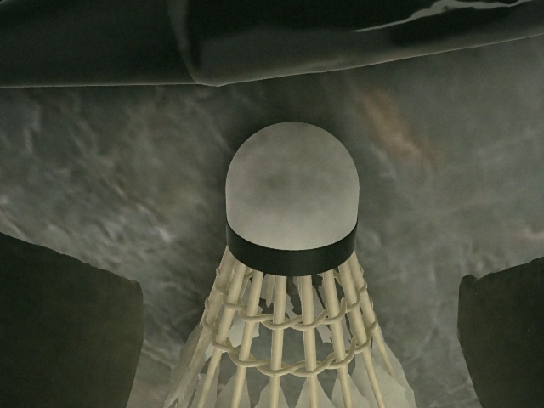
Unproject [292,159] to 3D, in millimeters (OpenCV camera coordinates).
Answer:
(4, -8, 102)

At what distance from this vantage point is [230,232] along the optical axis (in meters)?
0.113

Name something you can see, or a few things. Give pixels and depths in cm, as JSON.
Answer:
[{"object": "white shuttlecock", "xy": [291, 200], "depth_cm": 10.1}]

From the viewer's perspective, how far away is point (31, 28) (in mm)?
85

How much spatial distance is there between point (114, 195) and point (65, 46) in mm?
52

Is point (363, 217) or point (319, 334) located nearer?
point (363, 217)

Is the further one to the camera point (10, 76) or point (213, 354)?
point (213, 354)

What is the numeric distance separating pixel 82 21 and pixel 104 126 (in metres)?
0.039

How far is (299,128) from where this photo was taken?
10.7 centimetres

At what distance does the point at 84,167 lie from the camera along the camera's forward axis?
0.415 feet

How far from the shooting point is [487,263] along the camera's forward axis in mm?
148

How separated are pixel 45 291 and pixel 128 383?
0.128ft

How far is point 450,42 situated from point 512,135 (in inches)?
1.87

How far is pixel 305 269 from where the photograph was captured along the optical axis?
108mm

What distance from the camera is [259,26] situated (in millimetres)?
79

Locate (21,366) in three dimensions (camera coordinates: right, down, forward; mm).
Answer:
(-27, 18, 63)

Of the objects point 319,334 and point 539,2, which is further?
point 319,334

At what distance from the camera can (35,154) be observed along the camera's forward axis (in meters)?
0.124
